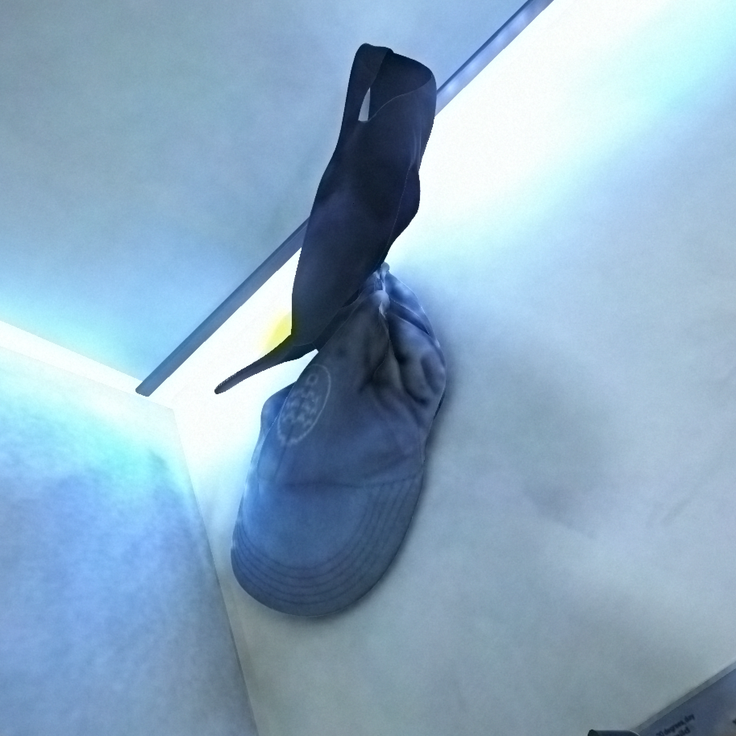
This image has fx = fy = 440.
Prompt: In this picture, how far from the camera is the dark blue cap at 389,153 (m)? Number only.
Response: 0.238

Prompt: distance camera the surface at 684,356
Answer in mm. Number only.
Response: 250

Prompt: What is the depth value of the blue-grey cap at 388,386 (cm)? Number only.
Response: 28.5

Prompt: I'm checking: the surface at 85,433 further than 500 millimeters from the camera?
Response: No.

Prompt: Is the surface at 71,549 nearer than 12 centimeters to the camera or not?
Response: No.

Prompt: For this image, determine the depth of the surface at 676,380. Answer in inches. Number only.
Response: 9.7

